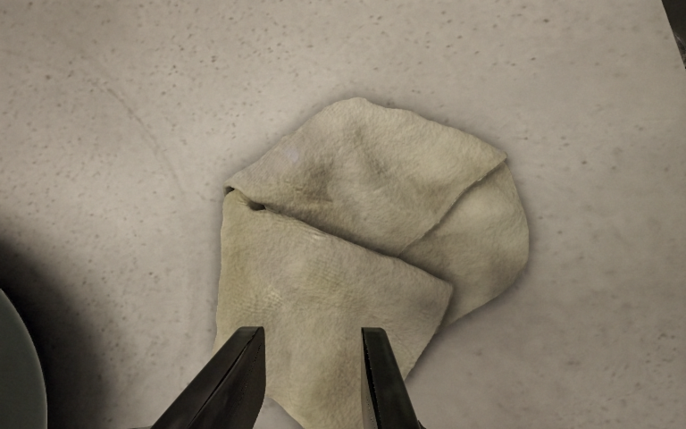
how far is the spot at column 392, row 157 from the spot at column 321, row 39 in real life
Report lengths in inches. Around 3.2 in, point to point.
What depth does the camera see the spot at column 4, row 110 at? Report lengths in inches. The spot at column 4, row 110 sits about 5.1 in away.
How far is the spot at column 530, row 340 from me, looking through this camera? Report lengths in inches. 5.0 in, roughly.
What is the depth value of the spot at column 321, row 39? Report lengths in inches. Estimated at 5.0 in.
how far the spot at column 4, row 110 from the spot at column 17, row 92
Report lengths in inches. They're about 0.5 in apart.
